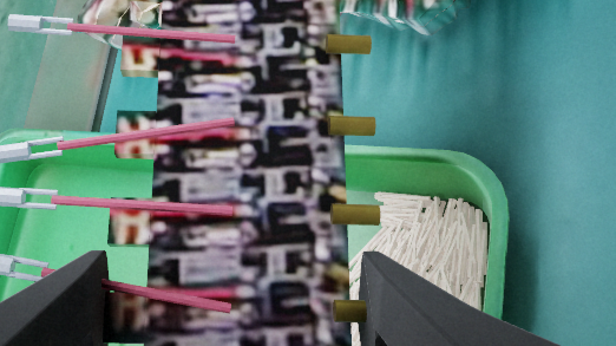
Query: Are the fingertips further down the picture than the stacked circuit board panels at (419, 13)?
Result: Yes.
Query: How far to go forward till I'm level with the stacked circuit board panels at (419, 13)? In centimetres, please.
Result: The stacked circuit board panels at (419, 13): 12.0 cm.
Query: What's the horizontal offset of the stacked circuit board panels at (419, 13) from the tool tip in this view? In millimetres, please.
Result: It's 59 mm to the right.
